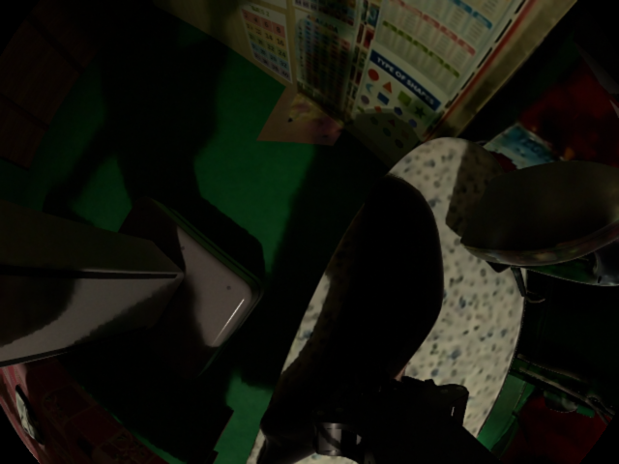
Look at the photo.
Which would the camera see as farther away: the spot at pixel (x=342, y=134) or the spot at pixel (x=194, y=354)? The spot at pixel (x=342, y=134).
Find the depth of the spot at pixel (x=384, y=228). Roughly is fine. 20 cm.
Range to the spot at pixel (x=80, y=211)? Roughly is fine. 99 cm.
In this picture, how far from the camera is the spot at pixel (x=83, y=375)? Roughly is fine. 83 cm.
Please report the distance between the lens and the spot at pixel (x=302, y=175). Roughly is fine. 100 cm.
What's the camera depth reading for the spot at pixel (x=130, y=392)? Roughly is fine. 83 cm.
What's the as-the-crow-flies distance from the spot at pixel (x=384, y=228) to the spot at pixel (x=302, y=175)? Roughly is fine. 83 cm.
